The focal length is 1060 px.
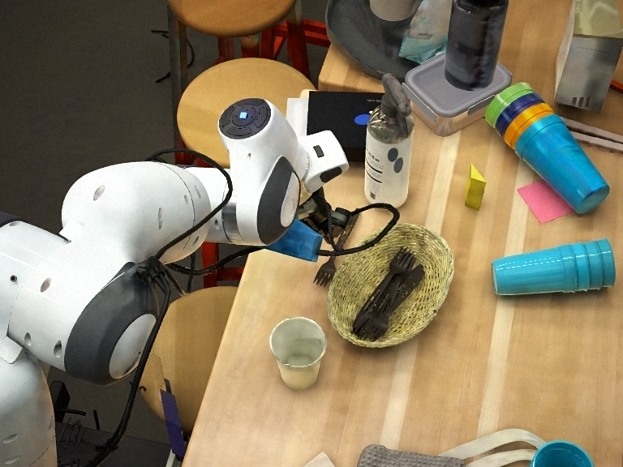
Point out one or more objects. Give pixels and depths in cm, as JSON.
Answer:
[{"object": "blue cup", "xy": [561, 158], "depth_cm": 168.1}, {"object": "black plastic utensil", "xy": [328, 266], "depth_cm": 165.2}, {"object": "dark water bottle", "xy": [475, 69], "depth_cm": 173.1}, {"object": "orange cup", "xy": [530, 113], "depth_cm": 171.9}, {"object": "rectangular box", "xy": [581, 89], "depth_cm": 175.2}]

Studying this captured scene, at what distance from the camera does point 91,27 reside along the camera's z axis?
3.316m

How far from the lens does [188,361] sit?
1776 mm

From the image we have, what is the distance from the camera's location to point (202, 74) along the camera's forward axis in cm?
214.4

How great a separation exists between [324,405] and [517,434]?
273mm

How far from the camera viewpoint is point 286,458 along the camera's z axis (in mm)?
1469

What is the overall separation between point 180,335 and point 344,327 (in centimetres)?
36.7

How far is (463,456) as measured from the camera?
4.816 ft

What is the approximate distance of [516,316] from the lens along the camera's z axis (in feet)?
5.252

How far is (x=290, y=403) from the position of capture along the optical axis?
151.8 centimetres

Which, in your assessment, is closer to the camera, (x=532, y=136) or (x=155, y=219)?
(x=155, y=219)

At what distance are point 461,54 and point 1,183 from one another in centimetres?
168.3

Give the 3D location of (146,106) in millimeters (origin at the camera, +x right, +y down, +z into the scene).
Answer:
(-487, -375, 3129)

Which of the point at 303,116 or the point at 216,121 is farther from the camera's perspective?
the point at 216,121

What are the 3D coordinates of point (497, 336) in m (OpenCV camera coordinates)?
(0.277, 0.154, 1.581)

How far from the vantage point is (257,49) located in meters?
2.286

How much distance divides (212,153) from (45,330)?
111.1cm

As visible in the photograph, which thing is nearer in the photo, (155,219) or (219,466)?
(155,219)
